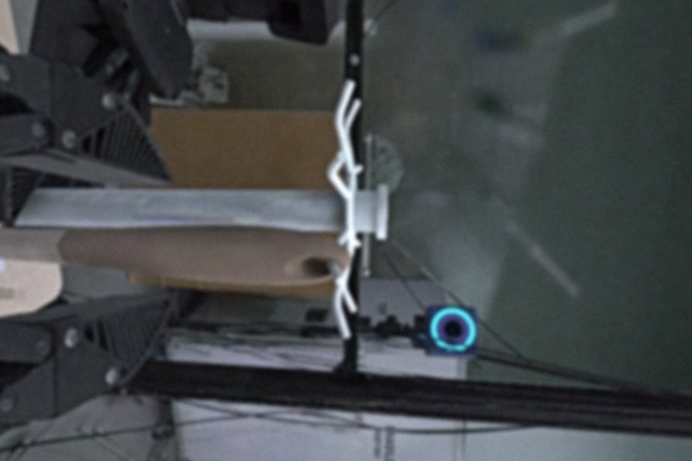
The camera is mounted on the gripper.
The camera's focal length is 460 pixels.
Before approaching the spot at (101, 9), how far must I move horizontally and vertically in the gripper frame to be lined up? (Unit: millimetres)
The alignment correction needed for the spot at (101, 9) in the tool frame is 54 mm to the left and 131 mm up.

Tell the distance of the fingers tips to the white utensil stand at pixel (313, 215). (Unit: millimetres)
The white utensil stand at pixel (313, 215) is 72 mm away.

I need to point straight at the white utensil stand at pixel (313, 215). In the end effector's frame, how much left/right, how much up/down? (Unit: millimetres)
To center the white utensil stand at pixel (313, 215) on the tool axis, the gripper moves 66 mm to the right and 17 mm up.

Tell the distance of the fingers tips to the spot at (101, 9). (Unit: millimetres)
The spot at (101, 9) is 150 mm away.

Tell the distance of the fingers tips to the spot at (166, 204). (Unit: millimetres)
The spot at (166, 204) is 33 mm away.

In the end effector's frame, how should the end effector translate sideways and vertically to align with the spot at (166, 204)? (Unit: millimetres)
To center the spot at (166, 204) on the tool axis, the gripper moves 3 mm to the left and 22 mm up.

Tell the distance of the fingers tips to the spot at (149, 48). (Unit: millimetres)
The spot at (149, 48) is 148 mm away.

